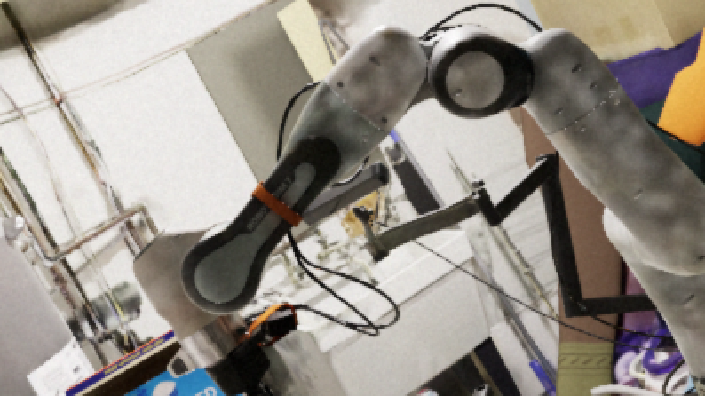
The point at (x=158, y=265) is at a depth of 5.0 feet.
distance from the point at (x=158, y=265) to the point at (x=441, y=347) is roughly 6.7 feet
The distance from the camera to the point at (x=27, y=388) is 8.1 feet.
In camera coordinates, the point at (x=439, y=348) has a depth of 11.4 feet.
Checking the point at (x=441, y=347) against the point at (x=183, y=272), the one with less depth is the point at (x=183, y=272).
Judging by eye, the point at (x=631, y=393) is 10.4 feet from the camera.
Looking through the camera, the point at (x=345, y=370) is about 10.9 feet away.
